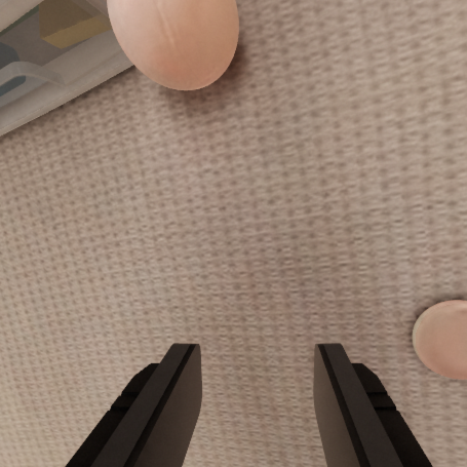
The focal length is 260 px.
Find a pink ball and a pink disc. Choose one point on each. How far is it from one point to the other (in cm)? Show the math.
Pink ball: pixel (173, 13), depth ≈ 10.9 cm
Pink disc: pixel (436, 332), depth ≈ 15.4 cm
Offset across the image ≈ 20.5 cm
Depth offset = 15.4 - 10.9 = 4.5 cm
Distance = sqrt(offset across the image^2 + depth offset^2) = sqrt(20.5^2 + 4.5^2) = 21.0 cm
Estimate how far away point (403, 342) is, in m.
0.166
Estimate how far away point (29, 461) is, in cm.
26.8
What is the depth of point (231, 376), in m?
0.198
